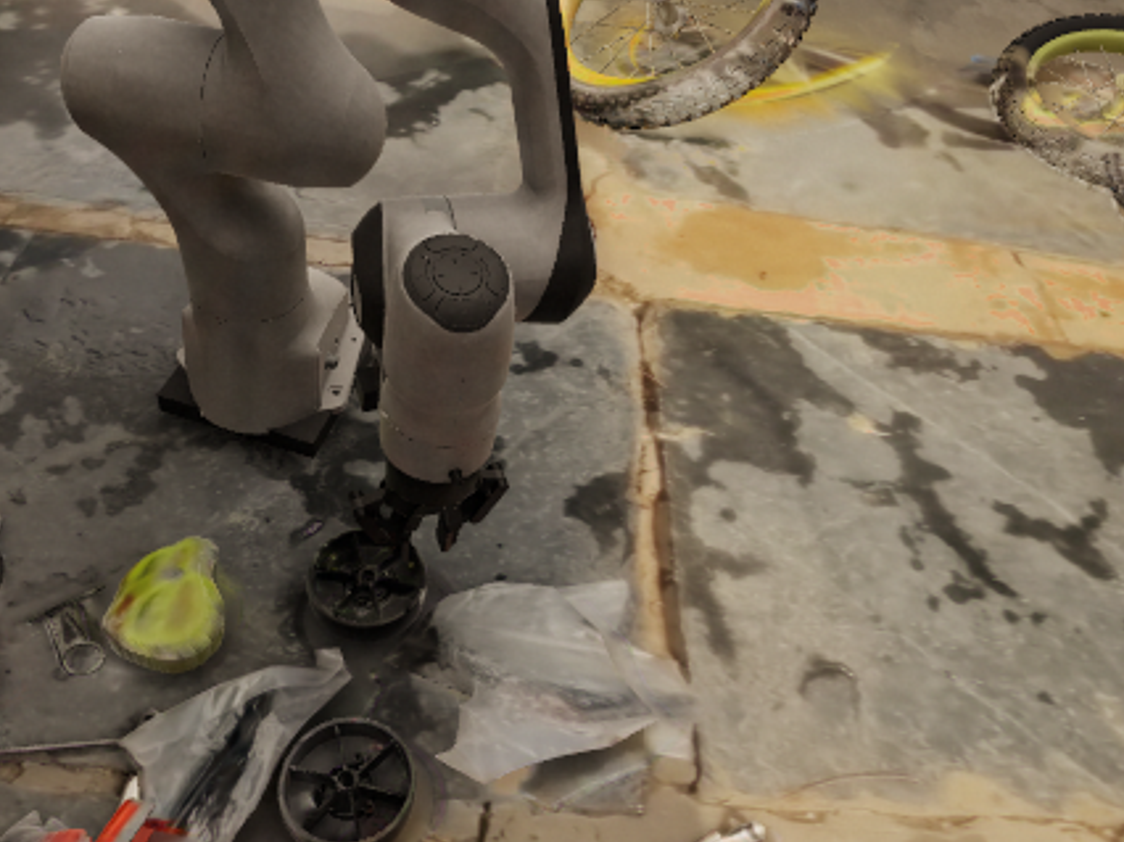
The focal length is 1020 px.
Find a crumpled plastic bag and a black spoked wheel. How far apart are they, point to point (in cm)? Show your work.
Crumpled plastic bag: at (222, 735), depth ~ 82.4 cm
Black spoked wheel: at (357, 568), depth ~ 94.9 cm
Difference in the image plane ~ 14.5 cm
Depth difference = 94.9 - 82.4 = 12.5 cm
Distance = sqrt(difference in the image plane**2 + depth difference**2) = sqrt(14.5**2 + 12.5**2) = 19.1 cm
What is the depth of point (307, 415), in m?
1.044
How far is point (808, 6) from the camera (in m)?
1.382
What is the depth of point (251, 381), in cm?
98.7
